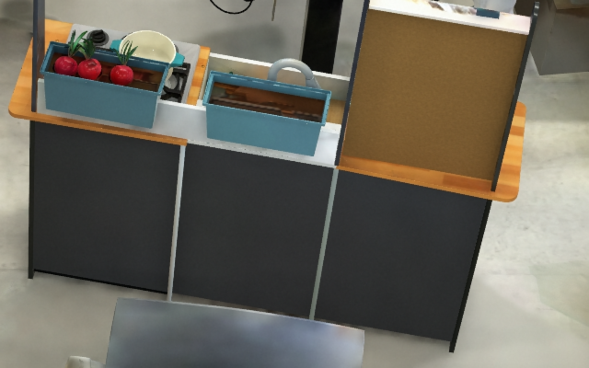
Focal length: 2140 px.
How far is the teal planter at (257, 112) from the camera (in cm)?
447.0
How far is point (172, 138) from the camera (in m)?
4.611
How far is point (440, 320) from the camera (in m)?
4.947
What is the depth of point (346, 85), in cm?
480.9
